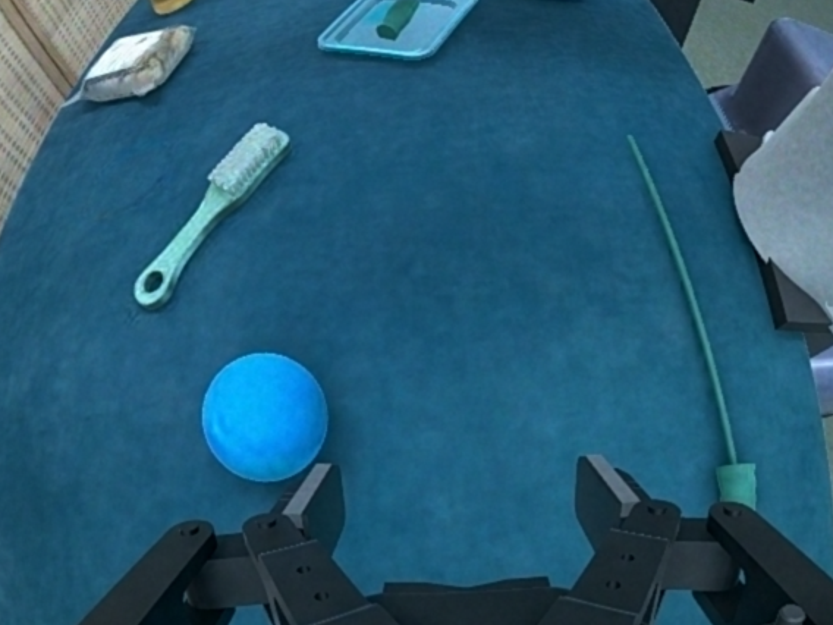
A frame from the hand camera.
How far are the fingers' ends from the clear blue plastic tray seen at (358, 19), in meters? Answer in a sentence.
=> Distance from the claw tips to the clear blue plastic tray seen at (358, 19) is estimated at 0.448m.
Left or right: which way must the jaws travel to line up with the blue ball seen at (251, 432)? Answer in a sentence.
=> In the photo, the blue ball seen at (251, 432) is found to the left of the gripper.
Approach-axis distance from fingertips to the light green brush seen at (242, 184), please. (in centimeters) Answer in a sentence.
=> Depth-wise, along the approach, the light green brush seen at (242, 184) lies in front of the fingers by 17.3cm.
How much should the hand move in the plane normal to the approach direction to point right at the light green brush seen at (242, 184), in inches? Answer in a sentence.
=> Aligning the claw with the light green brush seen at (242, 184) in gripper coordinates takes 5.8in left and 5.4in up.
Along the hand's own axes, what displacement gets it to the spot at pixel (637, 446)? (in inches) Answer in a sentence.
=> The hand-frame displacement from the fingertips to the spot at pixel (637, 446) is 4.0in right, 0.9in down and 3.7in forward.
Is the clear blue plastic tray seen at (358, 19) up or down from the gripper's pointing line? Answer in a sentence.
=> In the end effector's frame, pointing straight at the clear blue plastic tray seen at (358, 19) requires the gripper to move up.
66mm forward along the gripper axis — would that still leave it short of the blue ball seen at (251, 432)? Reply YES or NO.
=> NO
